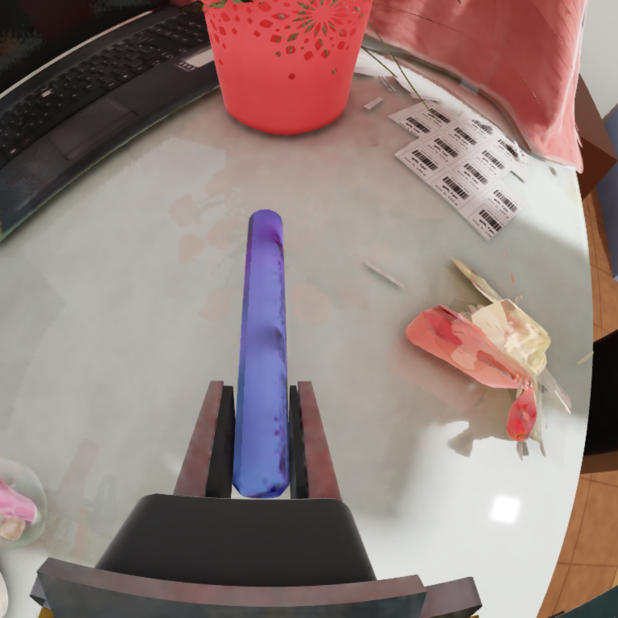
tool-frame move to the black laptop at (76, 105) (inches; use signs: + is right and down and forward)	[-8, -6, +12]
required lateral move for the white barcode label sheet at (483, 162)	right
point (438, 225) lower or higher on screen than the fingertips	higher
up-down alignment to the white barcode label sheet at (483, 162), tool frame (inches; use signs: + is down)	-3
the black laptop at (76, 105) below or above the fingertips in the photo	above
